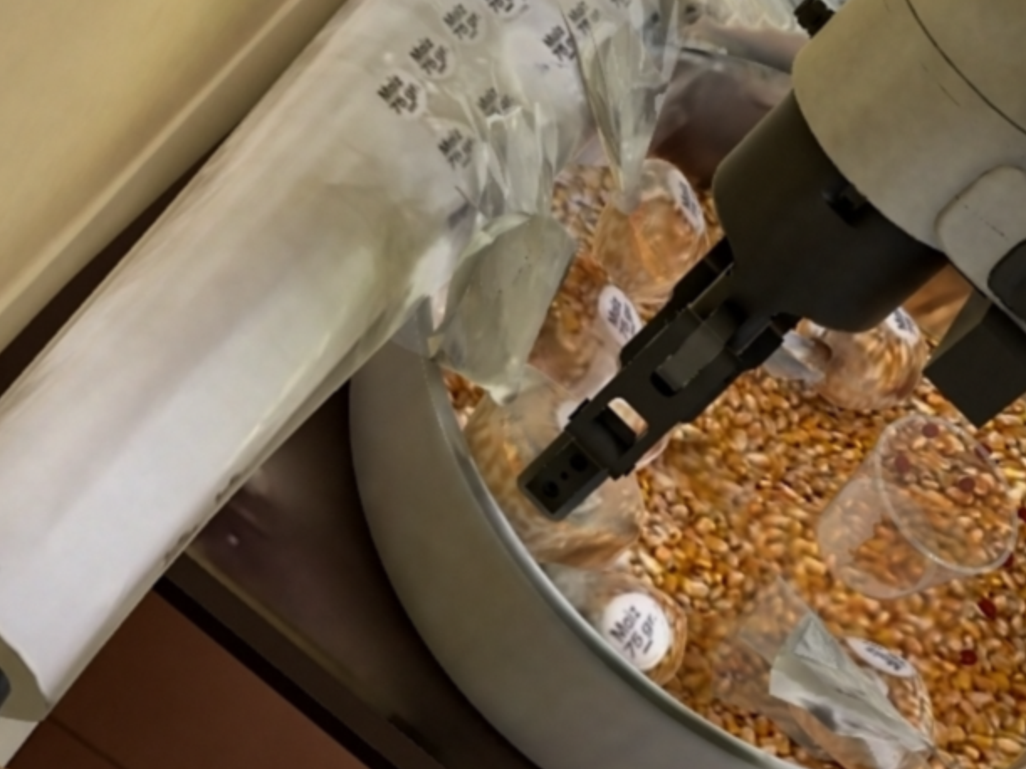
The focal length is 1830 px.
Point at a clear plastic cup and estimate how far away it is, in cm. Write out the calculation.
Pixel: (957, 506)
Endpoints: (867, 595), (982, 446)
Span in pixels = sqrt((982 - 867)**2 + (595 - 446)**2) = 188 px
Physical span ~ 8.5 cm
Distance = focal length * physical span / span in pixels = 1830 * 8.5 / 188 = 82.7 cm
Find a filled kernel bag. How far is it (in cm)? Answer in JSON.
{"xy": [837, 697], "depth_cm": 68.3}
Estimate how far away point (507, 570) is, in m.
0.687
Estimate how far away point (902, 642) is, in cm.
81.5
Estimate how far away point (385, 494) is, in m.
0.751
